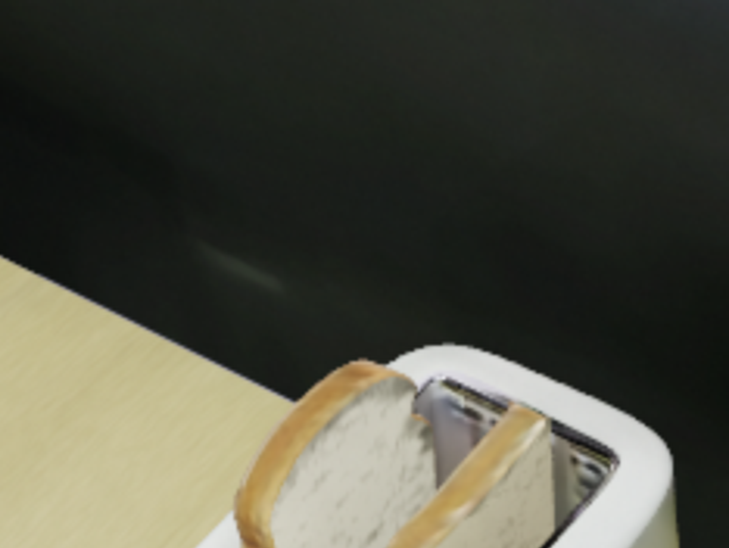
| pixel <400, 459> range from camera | 5 ft |
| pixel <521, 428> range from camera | 5 ft |
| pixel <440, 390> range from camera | 5 ft |
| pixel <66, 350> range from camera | 6 ft |
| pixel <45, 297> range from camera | 6 ft |
